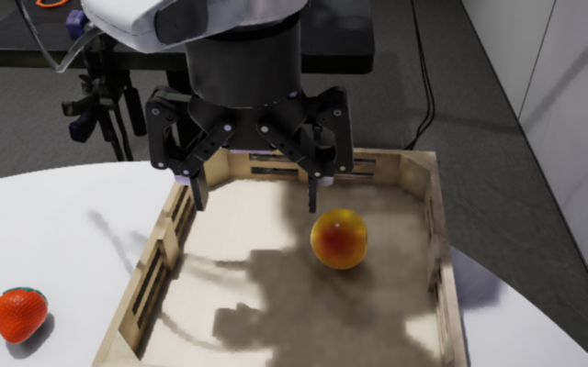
<question>Is the round fruit at (343,247) less than 87 centimeters away from where the picture was taken?
(A) No
(B) Yes</question>
<answer>(B)</answer>
<question>Estimate the distance from the camera to the red strawberry at (28,317).
(A) 45.8 centimeters
(B) 188.2 centimeters
(C) 22.6 centimeters
(D) 92.8 centimeters</question>
<answer>(A)</answer>
<question>Where along the depth axis is the point at (480,160), counting from the camera?
(A) 314.8 centimeters
(B) 184.9 centimeters</question>
<answer>(B)</answer>
<question>Which of these is closer to the viewer: the point at (258,53) or the point at (358,287)?
(A) the point at (358,287)
(B) the point at (258,53)</question>
<answer>(B)</answer>
<question>What is the depth value of the point at (456,95)?
(A) 334.5 centimeters
(B) 218.6 centimeters
(C) 142.9 centimeters
(D) 93.4 centimeters</question>
<answer>(B)</answer>
